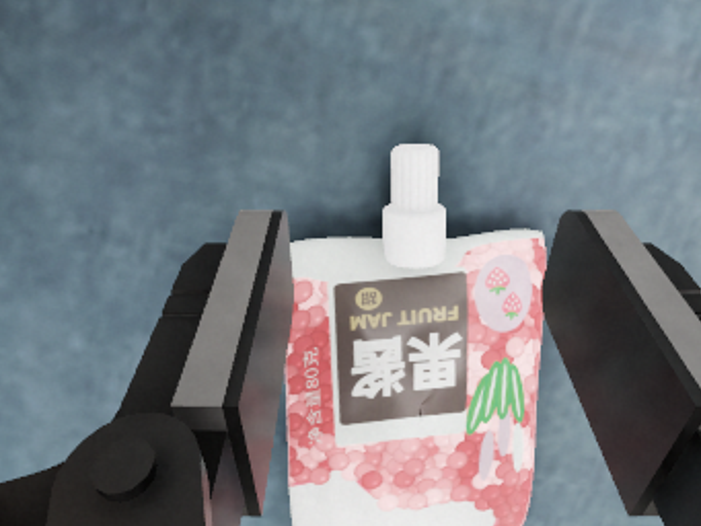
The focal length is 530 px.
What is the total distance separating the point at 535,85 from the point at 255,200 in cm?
9.3

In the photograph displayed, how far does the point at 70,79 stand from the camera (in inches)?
6.10

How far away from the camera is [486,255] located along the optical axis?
159 millimetres

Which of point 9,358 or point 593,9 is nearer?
point 593,9

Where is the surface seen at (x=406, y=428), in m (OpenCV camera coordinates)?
(0.018, 0.052, 0.173)

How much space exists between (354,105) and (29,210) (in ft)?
0.36

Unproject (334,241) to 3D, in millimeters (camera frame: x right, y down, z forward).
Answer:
(-5, -7, 162)

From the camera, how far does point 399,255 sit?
0.15 m

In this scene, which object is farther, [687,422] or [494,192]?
[494,192]

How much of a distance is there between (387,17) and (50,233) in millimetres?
127

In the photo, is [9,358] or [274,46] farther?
[9,358]

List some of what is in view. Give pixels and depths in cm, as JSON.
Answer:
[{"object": "red white spouted pouch", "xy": [414, 303], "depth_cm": 16.0}]

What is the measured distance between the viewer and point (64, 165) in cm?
16.4

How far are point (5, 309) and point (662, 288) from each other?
7.69 inches

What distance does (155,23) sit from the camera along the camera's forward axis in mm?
149

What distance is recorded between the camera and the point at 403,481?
181 millimetres

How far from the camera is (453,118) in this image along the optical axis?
0.516 feet

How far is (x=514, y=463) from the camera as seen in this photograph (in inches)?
7.25
